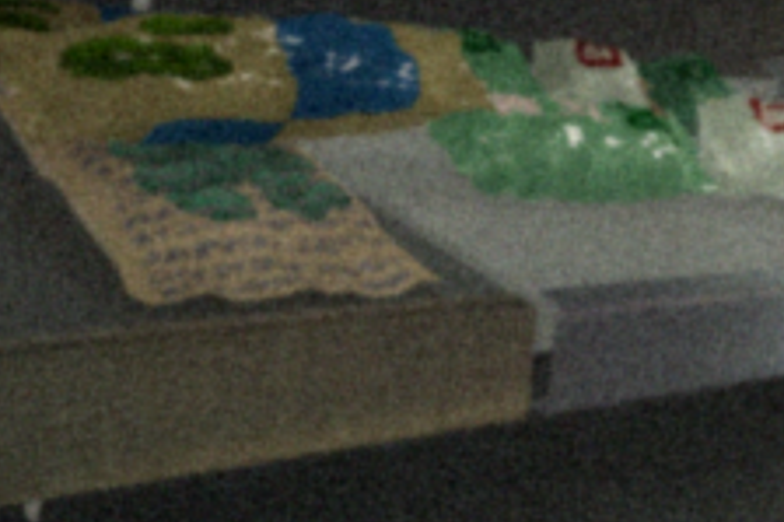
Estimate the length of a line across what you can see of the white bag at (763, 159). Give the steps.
Physical size ≈ 5.3 cm
Edge pixels: (760, 102), (766, 195)
Size in the image = √((766 - 760)² + (195 - 102)²) = 93 px
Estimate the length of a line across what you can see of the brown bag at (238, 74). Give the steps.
Physical size ≈ 5.2 cm
Edge pixels: (238, 17), (238, 147)
Size in the image = 147 - 17 = 130 px
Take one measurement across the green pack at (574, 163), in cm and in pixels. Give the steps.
Physical size ≈ 5.6 cm
Edge pixels: (574, 94), (574, 203)
Size in the image = 203 - 94 = 109 px
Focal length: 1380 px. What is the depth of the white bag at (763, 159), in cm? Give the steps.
Distance from the camera = focal length × physical size / size in the image = 1380 × 5.3 / 93 = 78.6 cm
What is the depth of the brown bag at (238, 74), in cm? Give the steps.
Distance from the camera = focal length × physical size / size in the image = 1380 × 5.2 / 130 = 55.2 cm
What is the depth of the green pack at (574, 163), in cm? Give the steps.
Distance from the camera = focal length × physical size / size in the image = 1380 × 5.6 / 109 = 70.9 cm
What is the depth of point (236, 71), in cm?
53.5
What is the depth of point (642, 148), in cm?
71.8
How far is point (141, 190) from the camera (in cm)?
51.6
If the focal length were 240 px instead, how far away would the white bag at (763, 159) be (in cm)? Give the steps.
Distance from the camera = focal length × physical size / size in the image = 240 × 5.3 / 93 = 13.7 cm
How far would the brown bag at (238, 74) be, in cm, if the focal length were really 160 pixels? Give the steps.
Distance from the camera = focal length × physical size / size in the image = 160 × 5.2 / 130 = 6.4 cm
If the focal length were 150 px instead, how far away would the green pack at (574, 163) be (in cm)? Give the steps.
Distance from the camera = focal length × physical size / size in the image = 150 × 5.6 / 109 = 7.7 cm
